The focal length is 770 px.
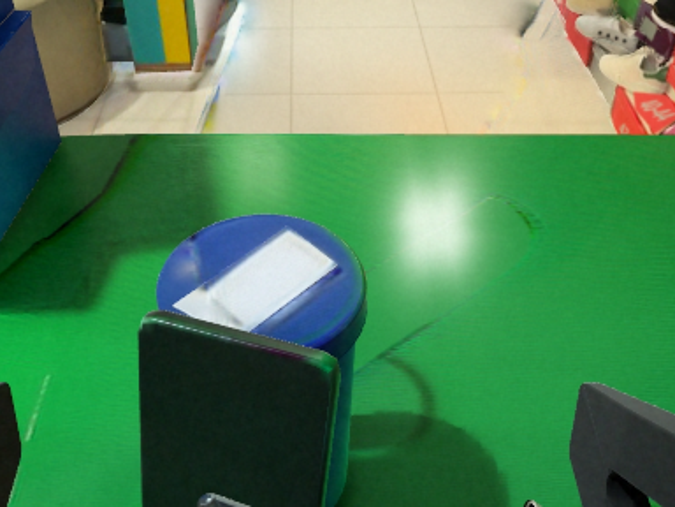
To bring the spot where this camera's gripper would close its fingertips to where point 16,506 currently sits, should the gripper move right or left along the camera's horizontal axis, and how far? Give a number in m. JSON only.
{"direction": "left", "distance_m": 0.164}

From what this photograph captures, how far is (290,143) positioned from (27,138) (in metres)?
0.213

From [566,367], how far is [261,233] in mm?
237

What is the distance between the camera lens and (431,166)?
64.0cm

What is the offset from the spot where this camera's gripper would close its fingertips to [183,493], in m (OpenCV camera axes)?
(-0.058, 0.075, 0.197)

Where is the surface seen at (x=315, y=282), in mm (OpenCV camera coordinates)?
(-9, 12, 324)

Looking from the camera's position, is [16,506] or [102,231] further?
[102,231]

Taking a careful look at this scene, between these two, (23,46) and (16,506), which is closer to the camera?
(16,506)

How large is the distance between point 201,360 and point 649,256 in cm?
39.2

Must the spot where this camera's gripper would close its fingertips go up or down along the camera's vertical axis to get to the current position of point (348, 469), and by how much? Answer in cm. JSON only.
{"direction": "down", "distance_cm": 9.3}

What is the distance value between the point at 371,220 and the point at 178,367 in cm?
31.4

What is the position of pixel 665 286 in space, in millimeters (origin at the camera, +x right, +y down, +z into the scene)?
(226, 22, 540)

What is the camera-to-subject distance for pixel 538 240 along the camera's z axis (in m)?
0.573

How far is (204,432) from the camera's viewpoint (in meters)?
0.302

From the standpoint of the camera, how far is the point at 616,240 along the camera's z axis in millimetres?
575

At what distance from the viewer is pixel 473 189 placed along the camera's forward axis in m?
0.618

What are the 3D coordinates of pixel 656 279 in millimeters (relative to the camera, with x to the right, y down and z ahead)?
(222, 18, 545)

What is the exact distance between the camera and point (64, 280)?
1.736 ft

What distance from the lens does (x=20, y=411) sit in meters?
0.447

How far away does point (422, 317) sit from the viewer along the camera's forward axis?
0.512 meters

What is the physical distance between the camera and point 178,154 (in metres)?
0.645

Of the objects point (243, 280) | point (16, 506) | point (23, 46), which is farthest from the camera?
point (23, 46)

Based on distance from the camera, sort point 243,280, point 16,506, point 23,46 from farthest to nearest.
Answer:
1. point 23,46
2. point 16,506
3. point 243,280

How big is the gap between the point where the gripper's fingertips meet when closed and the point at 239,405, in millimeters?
174

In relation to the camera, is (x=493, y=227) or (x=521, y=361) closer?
(x=521, y=361)

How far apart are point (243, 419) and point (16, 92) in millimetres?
383

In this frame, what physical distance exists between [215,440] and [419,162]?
390 millimetres
